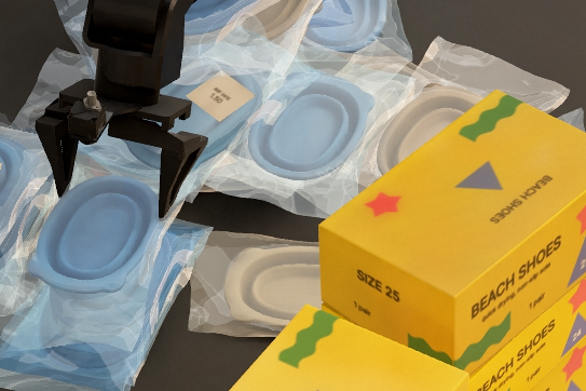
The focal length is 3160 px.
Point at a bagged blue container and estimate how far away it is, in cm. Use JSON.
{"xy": [304, 178], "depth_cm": 282.8}
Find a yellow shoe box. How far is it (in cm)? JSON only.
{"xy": [390, 263], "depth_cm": 235.7}
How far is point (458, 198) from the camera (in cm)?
240.6
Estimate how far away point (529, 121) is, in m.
2.47
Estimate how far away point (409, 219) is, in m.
2.39
